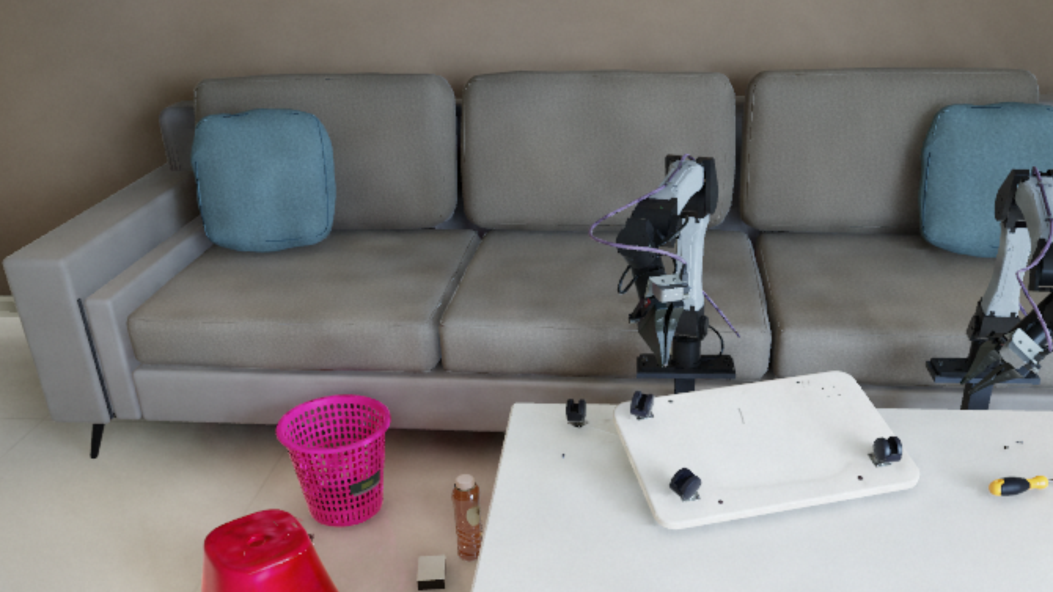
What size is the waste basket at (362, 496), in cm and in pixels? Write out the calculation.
True size ≈ 32.7 cm
Edge pixels: (321, 397), (372, 516)
Apparent size = sqrt((372 - 321)^2 + (516 - 397)^2) = 129 px
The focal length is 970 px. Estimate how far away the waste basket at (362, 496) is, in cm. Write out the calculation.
Distance from the camera = focal length * true size / apparent size = 970 * 32.7 / 129 = 245.9 cm
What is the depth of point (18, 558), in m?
2.314
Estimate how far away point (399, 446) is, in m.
2.709
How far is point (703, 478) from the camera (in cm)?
166.3
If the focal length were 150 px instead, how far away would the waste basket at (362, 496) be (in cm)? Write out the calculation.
Distance from the camera = focal length * true size / apparent size = 150 * 32.7 / 129 = 38.0 cm
